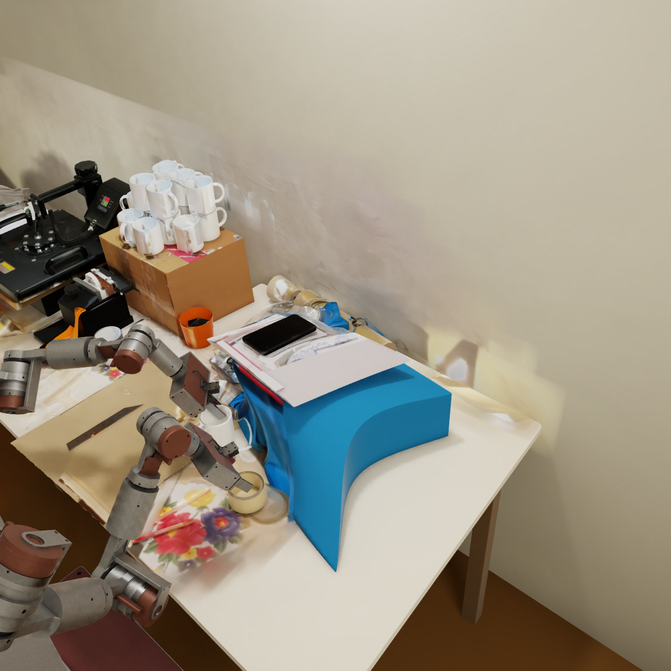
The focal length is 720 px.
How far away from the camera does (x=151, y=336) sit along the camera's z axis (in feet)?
5.561

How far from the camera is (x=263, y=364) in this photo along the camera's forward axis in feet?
5.922

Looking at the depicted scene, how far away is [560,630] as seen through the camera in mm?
2286

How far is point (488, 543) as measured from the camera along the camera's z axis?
2.058m

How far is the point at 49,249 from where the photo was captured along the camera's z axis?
242.8 centimetres

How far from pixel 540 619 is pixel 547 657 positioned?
12.3cm

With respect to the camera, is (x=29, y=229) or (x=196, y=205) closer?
(x=196, y=205)

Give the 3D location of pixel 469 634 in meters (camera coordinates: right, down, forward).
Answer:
(0.426, 0.946, 2.289)

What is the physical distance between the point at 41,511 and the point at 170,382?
102.2 cm

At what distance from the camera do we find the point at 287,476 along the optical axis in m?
1.795

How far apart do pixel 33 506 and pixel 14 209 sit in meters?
1.213

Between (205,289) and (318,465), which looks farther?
(205,289)

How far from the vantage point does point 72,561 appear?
8.396 ft

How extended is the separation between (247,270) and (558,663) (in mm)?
1558

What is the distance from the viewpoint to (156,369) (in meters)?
2.179

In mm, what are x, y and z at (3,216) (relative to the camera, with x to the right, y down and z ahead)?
(-1370, -490, 2982)

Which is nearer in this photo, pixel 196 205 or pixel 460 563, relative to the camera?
pixel 196 205
